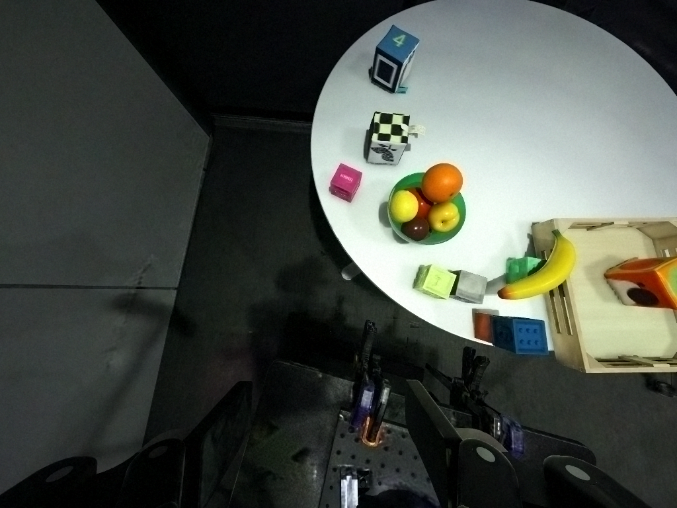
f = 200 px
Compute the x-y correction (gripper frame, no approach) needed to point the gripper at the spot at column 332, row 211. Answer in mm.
Shift 10 millimetres left and 207 millimetres up.
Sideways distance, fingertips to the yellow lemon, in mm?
Looks like 128 millimetres right.
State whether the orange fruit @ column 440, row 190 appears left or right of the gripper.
Right!
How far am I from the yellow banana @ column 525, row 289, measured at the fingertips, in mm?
It's 441 millimetres.
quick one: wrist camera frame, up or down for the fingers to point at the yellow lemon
Nudge it up.
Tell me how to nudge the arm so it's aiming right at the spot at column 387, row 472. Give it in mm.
I'd say 87 millimetres right and 270 millimetres down.
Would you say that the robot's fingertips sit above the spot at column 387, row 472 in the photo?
Yes.
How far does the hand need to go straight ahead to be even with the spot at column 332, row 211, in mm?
Roughly 364 millimetres ahead of the tips.
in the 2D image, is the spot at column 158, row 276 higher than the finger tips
Yes.
